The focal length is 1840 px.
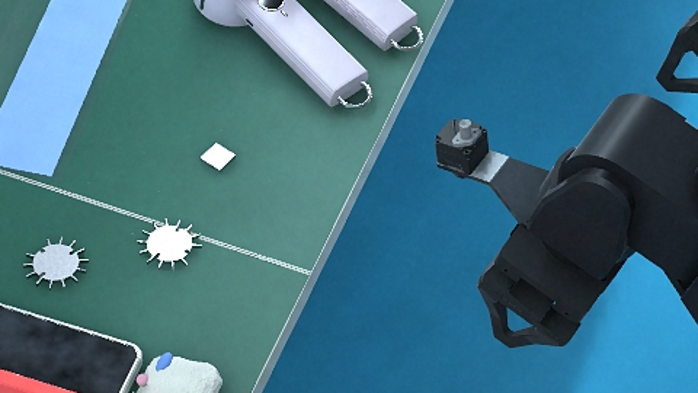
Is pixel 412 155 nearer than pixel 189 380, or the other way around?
pixel 189 380

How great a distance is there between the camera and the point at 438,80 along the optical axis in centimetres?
244.6

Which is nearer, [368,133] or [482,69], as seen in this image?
[368,133]

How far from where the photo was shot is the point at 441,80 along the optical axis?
8.024ft

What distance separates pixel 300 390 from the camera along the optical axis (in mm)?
2126

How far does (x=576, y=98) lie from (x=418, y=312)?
41.9 cm

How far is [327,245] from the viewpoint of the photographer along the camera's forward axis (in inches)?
54.94

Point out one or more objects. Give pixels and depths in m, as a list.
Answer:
- spiked disc [53, 258]: 1.363 m

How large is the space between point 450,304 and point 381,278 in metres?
0.090

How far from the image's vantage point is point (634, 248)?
3.516 ft

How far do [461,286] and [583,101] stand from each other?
0.357m

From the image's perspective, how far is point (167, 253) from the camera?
137.0 cm

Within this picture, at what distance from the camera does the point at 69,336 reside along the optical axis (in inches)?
51.61

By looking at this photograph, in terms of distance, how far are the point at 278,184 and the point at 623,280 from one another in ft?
3.018

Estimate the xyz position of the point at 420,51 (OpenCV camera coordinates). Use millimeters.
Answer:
(60, -120, 1519)

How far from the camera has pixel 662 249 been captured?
1.059 m

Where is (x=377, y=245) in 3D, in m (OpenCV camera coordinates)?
(0.035, 0.060, 2.265)

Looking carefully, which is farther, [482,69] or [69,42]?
[482,69]
